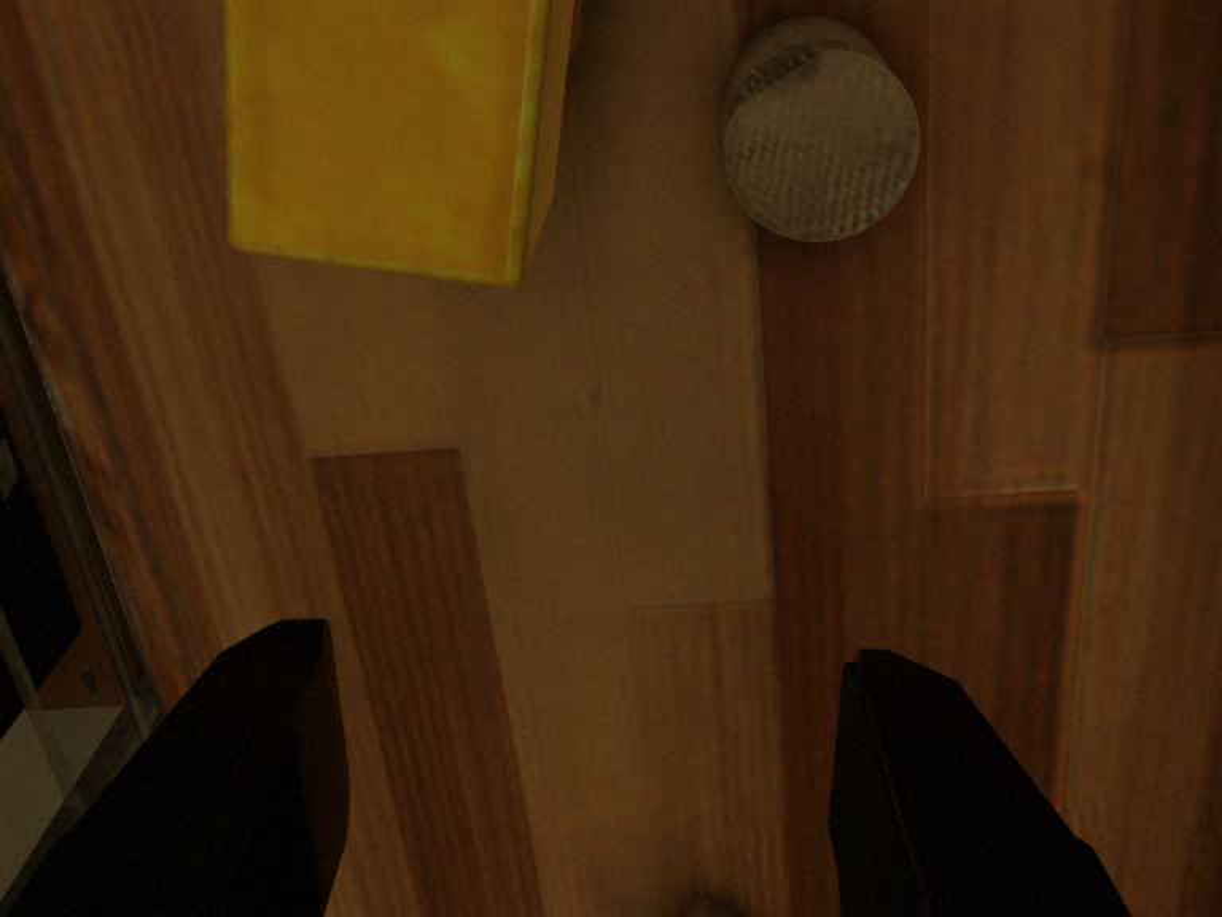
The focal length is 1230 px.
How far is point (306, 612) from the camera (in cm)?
26.1
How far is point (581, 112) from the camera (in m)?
0.21
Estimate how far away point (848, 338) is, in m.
0.22
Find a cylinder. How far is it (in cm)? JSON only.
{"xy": [791, 158], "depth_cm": 18.0}
